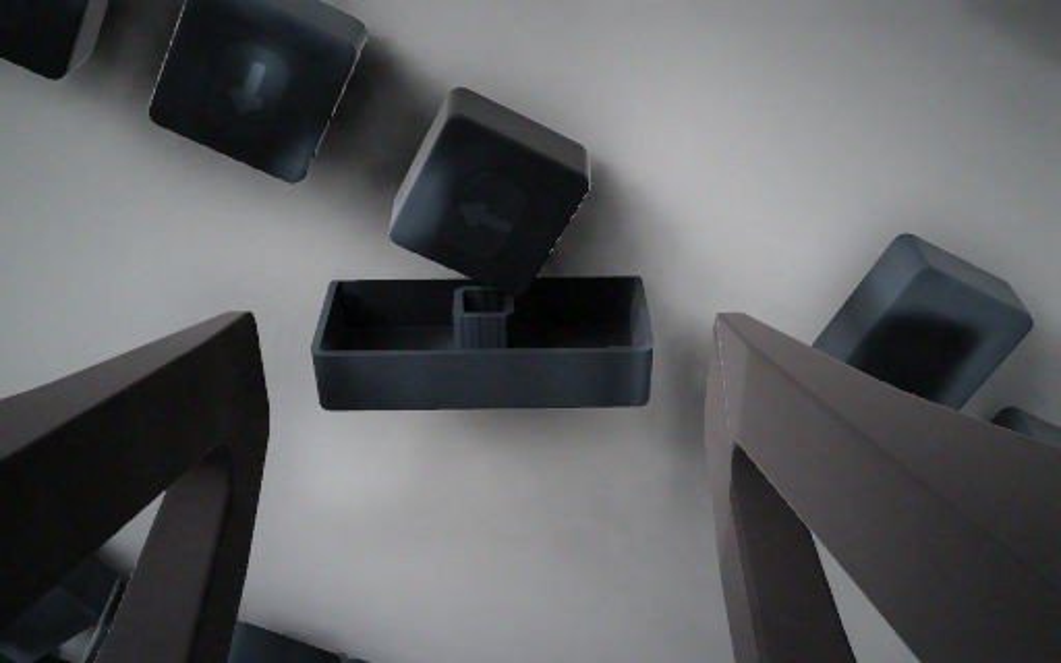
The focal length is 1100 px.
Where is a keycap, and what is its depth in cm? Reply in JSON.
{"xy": [483, 204], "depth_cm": 10.9}
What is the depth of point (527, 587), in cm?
15.1
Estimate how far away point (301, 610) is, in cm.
15.3
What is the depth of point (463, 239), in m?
0.11
